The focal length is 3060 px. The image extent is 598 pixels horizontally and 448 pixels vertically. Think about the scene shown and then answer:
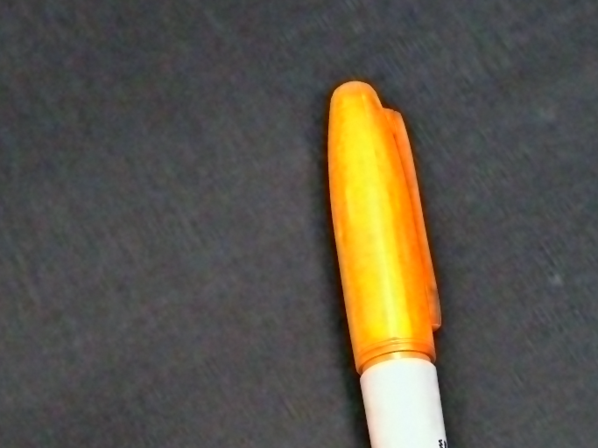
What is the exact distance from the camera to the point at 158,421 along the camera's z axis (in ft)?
1.643

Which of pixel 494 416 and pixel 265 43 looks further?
pixel 265 43

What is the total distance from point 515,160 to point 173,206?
5.8cm

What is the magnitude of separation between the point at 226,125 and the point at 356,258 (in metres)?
0.041

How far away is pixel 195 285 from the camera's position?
1.678 feet

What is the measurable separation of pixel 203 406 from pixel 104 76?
65 mm

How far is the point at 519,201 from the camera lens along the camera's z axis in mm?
516

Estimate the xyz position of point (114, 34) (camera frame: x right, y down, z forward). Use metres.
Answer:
(-0.032, -0.033, 0.534)

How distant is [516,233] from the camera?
0.513 m

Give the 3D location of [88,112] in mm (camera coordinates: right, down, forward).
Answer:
(-36, -19, 527)

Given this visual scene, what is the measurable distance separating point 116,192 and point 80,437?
1.78 inches

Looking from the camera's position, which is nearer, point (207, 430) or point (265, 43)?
point (207, 430)

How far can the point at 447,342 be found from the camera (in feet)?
1.657

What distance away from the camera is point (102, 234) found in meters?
0.517

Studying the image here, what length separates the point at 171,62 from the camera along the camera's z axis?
531mm

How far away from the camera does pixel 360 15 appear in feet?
1.750

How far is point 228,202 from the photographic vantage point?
1.700ft

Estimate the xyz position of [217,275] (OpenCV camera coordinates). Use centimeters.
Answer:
(-1.4, 0.9, 51.2)

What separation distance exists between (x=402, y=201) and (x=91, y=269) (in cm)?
5.4
